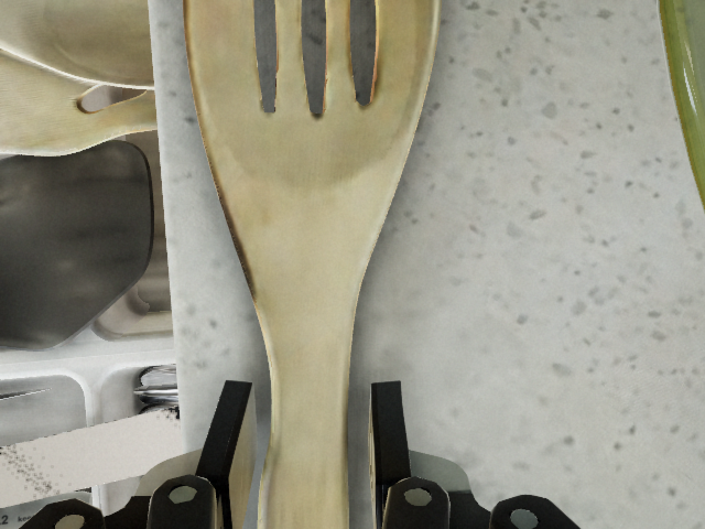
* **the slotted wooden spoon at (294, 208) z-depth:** 16.5 centimeters
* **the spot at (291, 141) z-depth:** 16.7 centimeters
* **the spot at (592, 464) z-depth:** 19.5 centimeters
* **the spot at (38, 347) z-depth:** 27.8 centimeters
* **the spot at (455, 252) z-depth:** 19.0 centimeters
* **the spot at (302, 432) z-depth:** 16.9 centimeters
